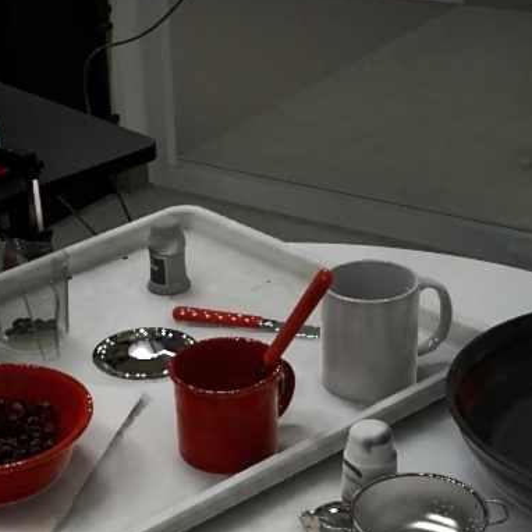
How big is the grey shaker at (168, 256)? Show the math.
True size ~ 7.8 cm
Opposite edges: (168, 215), (168, 296)
Size in the image = 296 - 215 = 81 px
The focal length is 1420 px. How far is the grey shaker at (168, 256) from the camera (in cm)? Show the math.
Distance from the camera = focal length * true size / size in the image = 1420 * 7.8 / 81 = 136.7 cm
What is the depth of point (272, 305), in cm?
136.0
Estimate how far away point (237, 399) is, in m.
1.077
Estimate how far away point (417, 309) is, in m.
1.167
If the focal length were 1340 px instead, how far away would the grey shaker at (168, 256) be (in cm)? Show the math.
Distance from the camera = focal length * true size / size in the image = 1340 * 7.8 / 81 = 129.0 cm
